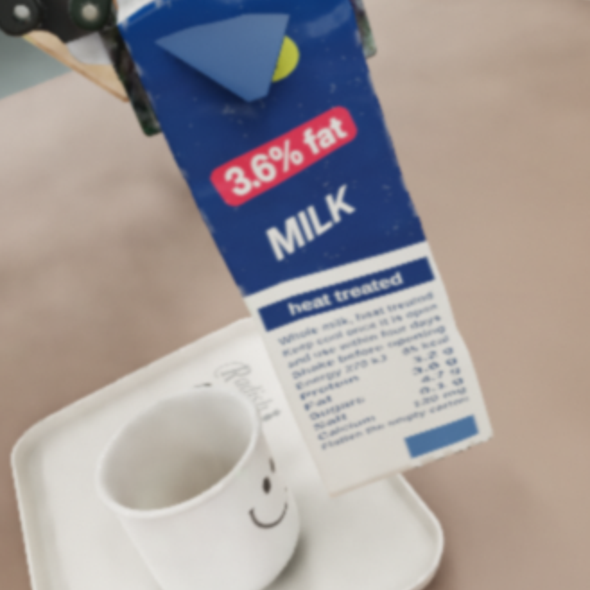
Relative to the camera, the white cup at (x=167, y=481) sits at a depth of 528mm.
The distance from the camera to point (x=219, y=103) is 264mm.
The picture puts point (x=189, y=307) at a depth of 770mm.
